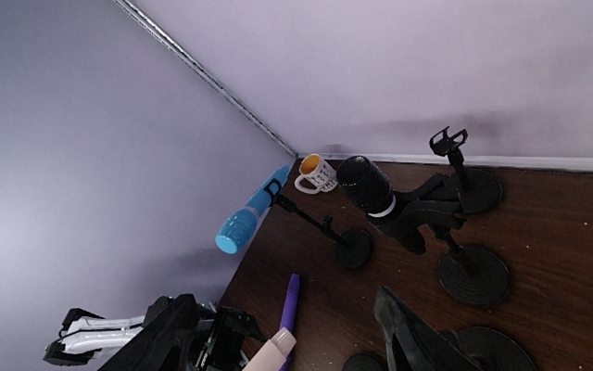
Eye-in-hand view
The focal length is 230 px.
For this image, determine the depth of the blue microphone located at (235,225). about 32.5 cm
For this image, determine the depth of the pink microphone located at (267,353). about 27.7 cm
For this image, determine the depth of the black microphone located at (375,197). about 21.9 cm
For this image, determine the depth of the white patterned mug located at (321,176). about 74.7 cm
